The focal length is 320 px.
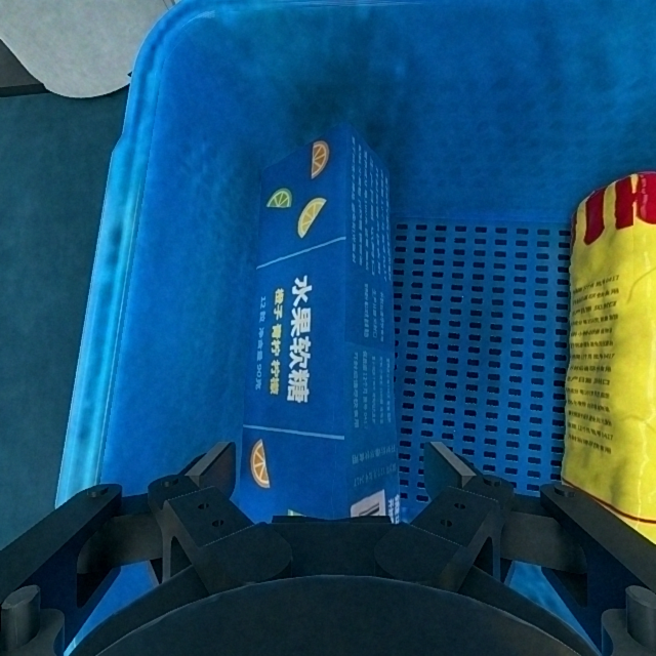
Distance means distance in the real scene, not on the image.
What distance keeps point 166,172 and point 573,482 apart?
23.4cm

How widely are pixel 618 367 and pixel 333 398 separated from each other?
12.6cm

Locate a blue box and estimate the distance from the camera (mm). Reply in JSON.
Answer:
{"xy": [314, 321], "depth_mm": 135}

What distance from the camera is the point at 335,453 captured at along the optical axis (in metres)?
0.117

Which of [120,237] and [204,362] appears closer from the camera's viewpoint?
[120,237]

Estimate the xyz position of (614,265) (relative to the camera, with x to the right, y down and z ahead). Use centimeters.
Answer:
(13.3, -2.9, 14.7)

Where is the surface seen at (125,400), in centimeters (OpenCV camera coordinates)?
(-7.2, 2.6, 11.3)

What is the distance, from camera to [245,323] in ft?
0.568

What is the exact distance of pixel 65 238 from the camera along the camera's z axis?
24.0 cm

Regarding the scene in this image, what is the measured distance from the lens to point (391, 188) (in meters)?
0.189

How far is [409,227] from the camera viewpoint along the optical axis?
20.3cm

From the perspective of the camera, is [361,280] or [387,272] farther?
[387,272]

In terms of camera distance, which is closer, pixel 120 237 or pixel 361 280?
pixel 120 237

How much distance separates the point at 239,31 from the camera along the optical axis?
0.124 metres

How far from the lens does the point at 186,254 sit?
0.440 feet

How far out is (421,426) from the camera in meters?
0.191

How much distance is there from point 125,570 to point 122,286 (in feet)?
0.342

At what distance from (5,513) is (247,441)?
220mm
